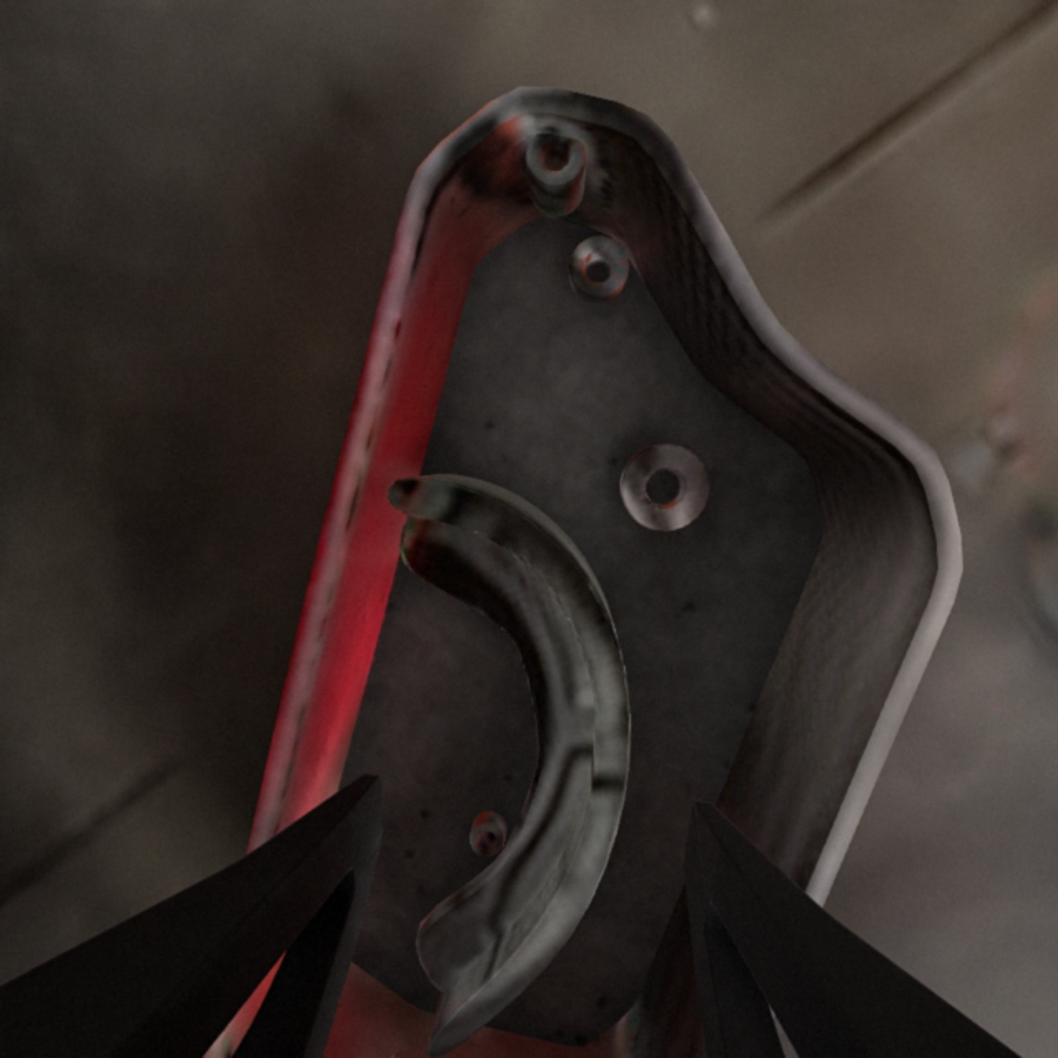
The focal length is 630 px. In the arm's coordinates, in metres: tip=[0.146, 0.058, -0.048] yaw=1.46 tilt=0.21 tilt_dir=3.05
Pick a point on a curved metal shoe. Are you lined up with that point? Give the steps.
Curved metal shoe: at (562, 634)
Where the gripper would land: (536, 777)
Offset right in the image ~ 0.003 m
Offset up in the image ~ 0.029 m
Image right, in the arm's axes = (cos(yaw), sin(yaw)) = (cos(1.46), sin(1.46)) = (0.111, 0.994)
Image up, in the arm's axes = (-sin(yaw), cos(yaw)) = (-0.994, 0.111)
Move = offset right * image right + offset up * image up = 0.003 * (0.111, 0.994) + 0.029 * (-0.994, 0.111) = (-0.028, 0.006) m
Goal = tip + move = (0.146, 0.058) + (-0.028, 0.006) = (0.118, 0.064) m
Length of the move = sqrt((-0.028)**2 + 0.006**2) = 0.029 m
Lined up (within 0.02 m)? 0.029 >= 0.02, so no
